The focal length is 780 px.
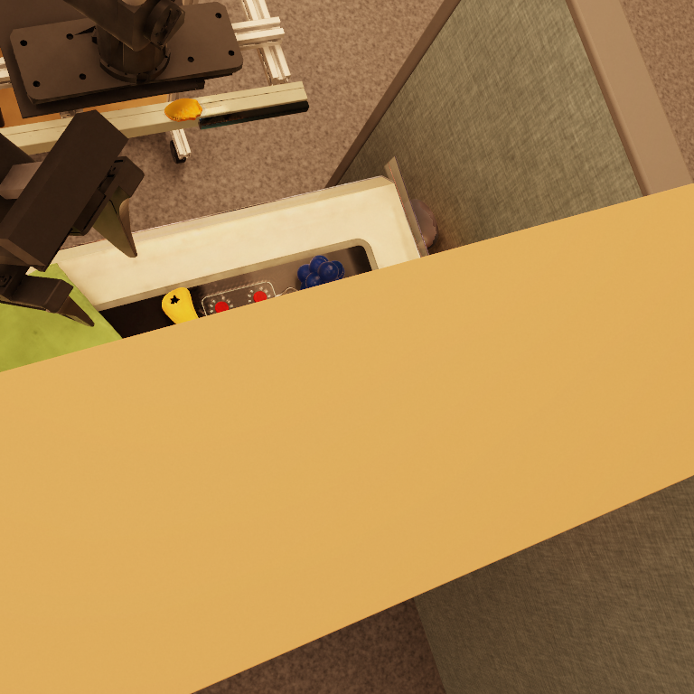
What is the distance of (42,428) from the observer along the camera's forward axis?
0.24 meters

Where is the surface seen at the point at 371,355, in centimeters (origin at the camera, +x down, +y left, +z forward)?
(0.3, -0.9, 28.0)

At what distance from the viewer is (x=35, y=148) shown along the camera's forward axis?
27.56 inches

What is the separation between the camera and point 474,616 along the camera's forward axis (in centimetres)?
112.3

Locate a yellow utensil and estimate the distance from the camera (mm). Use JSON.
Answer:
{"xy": [186, 306], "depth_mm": 693}

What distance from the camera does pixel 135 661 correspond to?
239 mm

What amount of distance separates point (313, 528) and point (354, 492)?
19 millimetres

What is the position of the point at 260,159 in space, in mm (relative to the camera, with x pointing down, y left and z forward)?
(-348, 160, 1447)

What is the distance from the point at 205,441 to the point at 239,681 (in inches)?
44.25

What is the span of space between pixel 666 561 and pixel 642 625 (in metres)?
0.10

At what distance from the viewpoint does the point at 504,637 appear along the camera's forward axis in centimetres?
104.8

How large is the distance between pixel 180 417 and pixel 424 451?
0.09 m

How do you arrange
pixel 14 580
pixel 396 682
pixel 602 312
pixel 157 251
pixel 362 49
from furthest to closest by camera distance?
pixel 362 49, pixel 396 682, pixel 157 251, pixel 602 312, pixel 14 580

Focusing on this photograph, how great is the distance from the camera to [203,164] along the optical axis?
1.41m

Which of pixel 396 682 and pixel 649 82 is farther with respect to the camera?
pixel 396 682

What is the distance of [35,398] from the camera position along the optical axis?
0.807ft

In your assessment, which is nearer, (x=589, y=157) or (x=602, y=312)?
(x=602, y=312)

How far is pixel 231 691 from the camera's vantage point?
4.091 feet
